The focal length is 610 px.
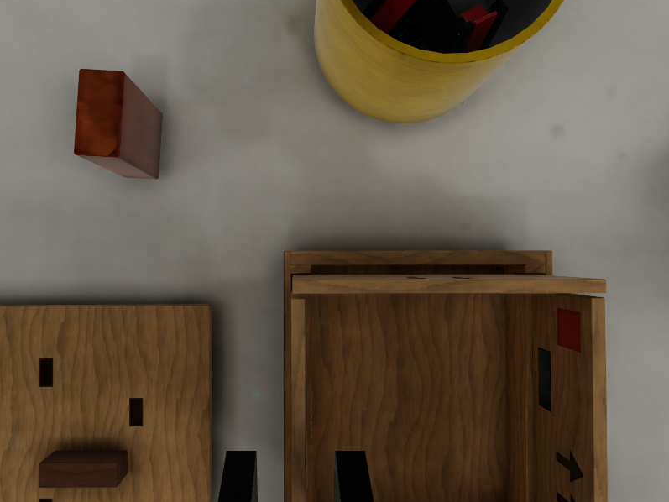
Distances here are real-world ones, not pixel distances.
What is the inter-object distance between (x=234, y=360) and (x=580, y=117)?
17.9 centimetres

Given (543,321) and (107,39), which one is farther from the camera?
(107,39)

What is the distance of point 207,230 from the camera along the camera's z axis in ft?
0.830

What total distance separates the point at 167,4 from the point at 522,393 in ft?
0.692

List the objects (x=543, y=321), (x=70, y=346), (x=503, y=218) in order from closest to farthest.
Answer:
1. (x=543, y=321)
2. (x=70, y=346)
3. (x=503, y=218)

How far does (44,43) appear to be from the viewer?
0.818 feet

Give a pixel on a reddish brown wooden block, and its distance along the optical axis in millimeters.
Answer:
(116, 132), 193 millimeters

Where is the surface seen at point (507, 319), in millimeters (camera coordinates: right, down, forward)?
(66, 26, 239)

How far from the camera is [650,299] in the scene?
10.42 inches

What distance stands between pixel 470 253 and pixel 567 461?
2.88 inches

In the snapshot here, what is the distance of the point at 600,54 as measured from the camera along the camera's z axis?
10.42 inches

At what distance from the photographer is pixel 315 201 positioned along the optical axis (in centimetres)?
25.6

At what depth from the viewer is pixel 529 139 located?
26.2 centimetres

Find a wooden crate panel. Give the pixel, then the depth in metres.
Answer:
(300,436), 0.172 metres

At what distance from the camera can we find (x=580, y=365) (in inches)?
7.30

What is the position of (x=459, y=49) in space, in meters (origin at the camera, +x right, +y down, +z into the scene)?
(0.043, -0.070, 0.211)

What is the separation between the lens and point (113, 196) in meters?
0.250

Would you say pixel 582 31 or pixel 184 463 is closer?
pixel 184 463

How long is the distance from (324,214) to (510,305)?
8.2 centimetres
